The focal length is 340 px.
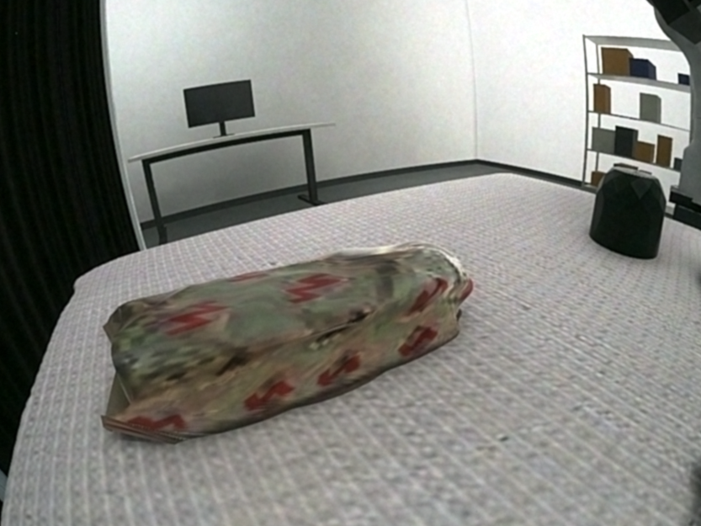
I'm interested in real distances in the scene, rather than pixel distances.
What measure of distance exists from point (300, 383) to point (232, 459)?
0.122 ft

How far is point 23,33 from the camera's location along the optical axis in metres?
0.224

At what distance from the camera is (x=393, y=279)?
0.421 ft

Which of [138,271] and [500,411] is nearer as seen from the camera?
[500,411]

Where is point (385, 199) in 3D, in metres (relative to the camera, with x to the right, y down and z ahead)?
(0.042, -0.075, 0.389)

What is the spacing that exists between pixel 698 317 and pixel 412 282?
205mm

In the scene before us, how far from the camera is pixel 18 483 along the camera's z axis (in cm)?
6.3

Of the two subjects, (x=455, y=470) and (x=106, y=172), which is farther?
(x=106, y=172)

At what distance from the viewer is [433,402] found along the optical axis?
0.383ft

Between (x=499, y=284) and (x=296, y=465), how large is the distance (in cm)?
15.7

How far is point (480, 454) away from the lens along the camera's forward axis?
0.306 feet

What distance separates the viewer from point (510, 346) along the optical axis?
0.141 metres

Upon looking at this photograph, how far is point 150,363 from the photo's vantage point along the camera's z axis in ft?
0.325

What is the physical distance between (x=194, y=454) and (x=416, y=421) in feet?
0.262

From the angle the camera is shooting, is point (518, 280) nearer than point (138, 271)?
Yes

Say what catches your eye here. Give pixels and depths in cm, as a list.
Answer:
- foil packet [304, 347]: 11.1 cm
- black container [630, 223]: 20.6 cm

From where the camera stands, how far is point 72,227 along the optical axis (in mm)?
390

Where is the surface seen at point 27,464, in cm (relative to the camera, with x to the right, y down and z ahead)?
(-13.0, 8.4, 7.2)
